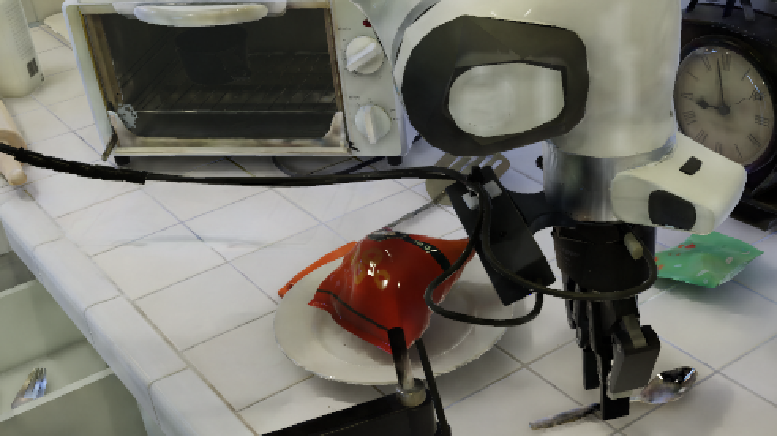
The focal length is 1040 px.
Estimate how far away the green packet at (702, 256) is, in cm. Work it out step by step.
Real size ~ 7.8 cm
Edge pixels: (661, 249), (745, 265)
Size in pixels = sqrt((745 - 661)**2 + (265 - 249)**2) = 86 px
Depth = focal length * real size / size in pixels = 1040 * 7.8 / 86 = 94.3 cm
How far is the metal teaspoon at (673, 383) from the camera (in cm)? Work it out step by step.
Real size ~ 5.2 cm
Edge pixels: (638, 401), (697, 371)
Size in pixels = sqrt((697 - 638)**2 + (401 - 371)**2) = 66 px
Depth = focal length * real size / size in pixels = 1040 * 5.2 / 66 = 81.9 cm
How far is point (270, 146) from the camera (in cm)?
118.2
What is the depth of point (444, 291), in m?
0.891
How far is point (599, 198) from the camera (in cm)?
66.3
